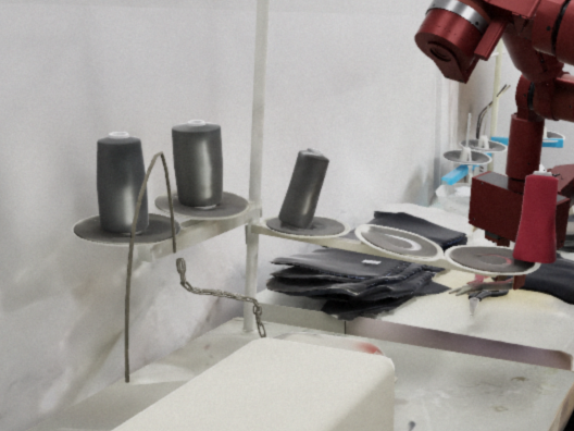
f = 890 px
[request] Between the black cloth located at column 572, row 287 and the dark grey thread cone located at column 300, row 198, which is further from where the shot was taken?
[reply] The black cloth
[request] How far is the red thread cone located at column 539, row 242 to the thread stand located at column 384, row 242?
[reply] Approx. 20.2 centimeters
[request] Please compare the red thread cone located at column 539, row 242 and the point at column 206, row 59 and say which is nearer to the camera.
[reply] The red thread cone located at column 539, row 242
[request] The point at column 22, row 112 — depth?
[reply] Approx. 104.2 centimeters
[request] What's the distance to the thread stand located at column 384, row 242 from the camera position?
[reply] Approx. 115.5 centimeters
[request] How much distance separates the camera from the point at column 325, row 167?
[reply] Approx. 119.9 centimeters
